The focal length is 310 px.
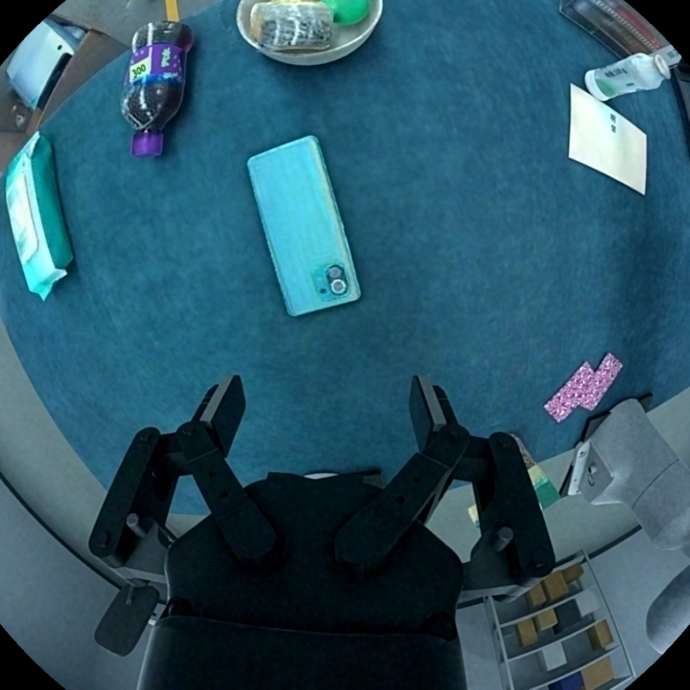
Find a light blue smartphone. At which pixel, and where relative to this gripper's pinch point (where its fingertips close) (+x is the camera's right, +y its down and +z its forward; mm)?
(302,197), offset (-27, -147, 86)

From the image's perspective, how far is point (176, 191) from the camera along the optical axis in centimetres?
24.1

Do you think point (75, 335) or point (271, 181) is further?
point (75, 335)

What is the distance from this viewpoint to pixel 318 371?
0.323m

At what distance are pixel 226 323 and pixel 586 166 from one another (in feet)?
1.410

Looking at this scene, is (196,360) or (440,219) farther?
(196,360)

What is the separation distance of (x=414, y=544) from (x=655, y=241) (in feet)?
1.565

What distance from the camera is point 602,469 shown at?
0.330 meters

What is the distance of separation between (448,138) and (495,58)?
4.55 inches

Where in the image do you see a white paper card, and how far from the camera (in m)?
(620,160), 0.204 m

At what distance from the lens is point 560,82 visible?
0.178m

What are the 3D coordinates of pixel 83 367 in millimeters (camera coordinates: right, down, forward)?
(-378, 33, 329)

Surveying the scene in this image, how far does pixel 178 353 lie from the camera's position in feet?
1.037

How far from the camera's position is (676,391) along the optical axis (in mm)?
349

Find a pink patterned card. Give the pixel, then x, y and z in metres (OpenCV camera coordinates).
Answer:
[568, 394], at (0.305, 0.067, 0.336)

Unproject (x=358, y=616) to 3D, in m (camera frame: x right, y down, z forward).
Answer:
(0.003, 0.063, 0.051)

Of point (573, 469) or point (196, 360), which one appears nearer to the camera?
point (196, 360)

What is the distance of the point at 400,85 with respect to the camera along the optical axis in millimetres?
201

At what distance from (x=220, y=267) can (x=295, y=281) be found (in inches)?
3.06

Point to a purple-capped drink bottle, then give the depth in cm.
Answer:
[145, 85], 14.8 cm

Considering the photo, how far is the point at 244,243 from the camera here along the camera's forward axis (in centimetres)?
26.6
